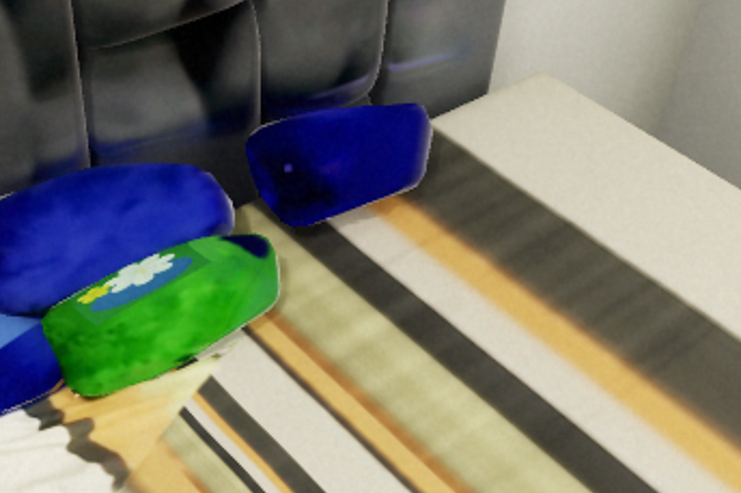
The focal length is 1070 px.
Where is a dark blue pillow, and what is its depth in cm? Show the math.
Position in the image: (390, 141)
Edge pixels: (329, 109), (358, 208)
Size in the image = sqrt((358 - 329)^2 + (208 - 109)^2) = 103 px
True size: about 16.7 cm
Distance = focal length * true size / size in the image = 1070 * 16.7 / 103 = 173.5 cm
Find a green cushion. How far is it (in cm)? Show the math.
Position in the image: (106, 330)
Edge pixels: (58, 363), (275, 255)
Size in the image = sqrt((275 - 58)^2 + (363 - 255)^2) = 242 px
True size: about 33.9 cm
Distance = focal length * true size / size in the image = 1070 * 33.9 / 242 = 149.9 cm
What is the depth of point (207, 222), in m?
1.503
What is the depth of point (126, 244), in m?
1.458
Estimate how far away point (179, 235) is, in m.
1.484
